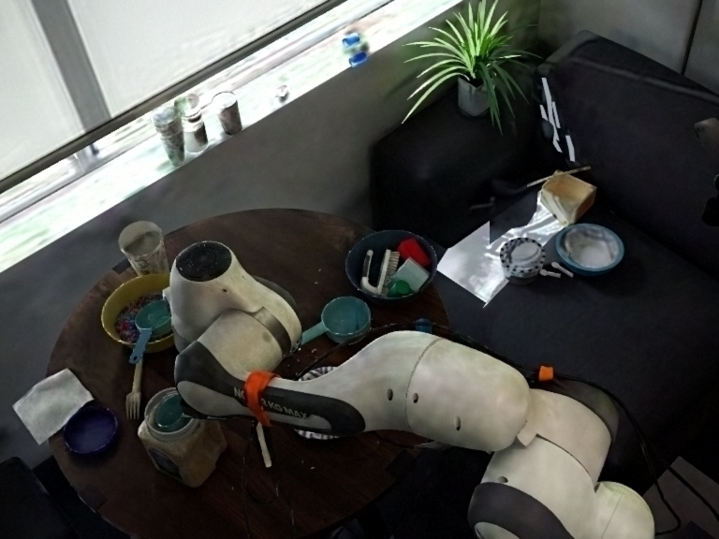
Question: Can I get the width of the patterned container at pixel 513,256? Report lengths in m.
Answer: 0.13 m

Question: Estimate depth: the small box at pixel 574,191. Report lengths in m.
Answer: 2.74 m

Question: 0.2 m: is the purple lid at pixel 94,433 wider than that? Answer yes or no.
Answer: no

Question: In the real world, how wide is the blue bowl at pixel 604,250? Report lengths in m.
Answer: 0.19 m

